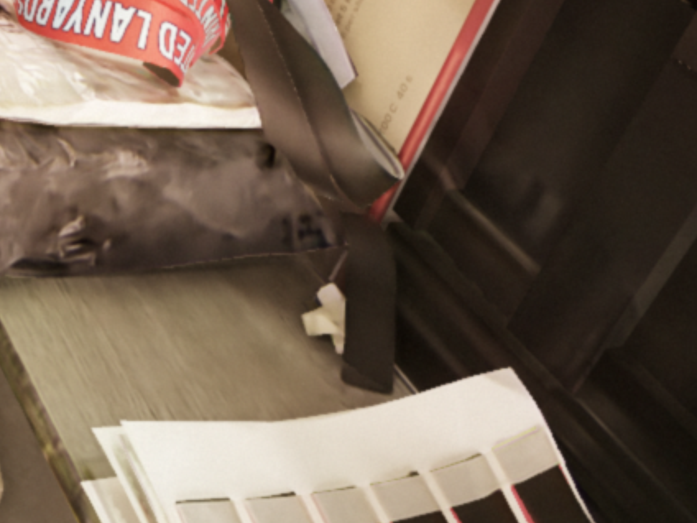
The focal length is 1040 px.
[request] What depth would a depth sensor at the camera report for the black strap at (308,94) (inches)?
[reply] 21.1 inches
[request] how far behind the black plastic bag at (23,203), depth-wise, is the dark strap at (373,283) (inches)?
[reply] 4.4 inches
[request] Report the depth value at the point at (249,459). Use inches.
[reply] 16.4 inches
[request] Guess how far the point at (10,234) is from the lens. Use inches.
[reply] 18.6 inches
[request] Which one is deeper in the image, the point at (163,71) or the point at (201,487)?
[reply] the point at (163,71)
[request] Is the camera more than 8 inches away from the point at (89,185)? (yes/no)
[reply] yes
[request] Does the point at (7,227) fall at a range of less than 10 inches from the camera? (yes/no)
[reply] no
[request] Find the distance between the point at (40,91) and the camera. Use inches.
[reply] 17.4 inches
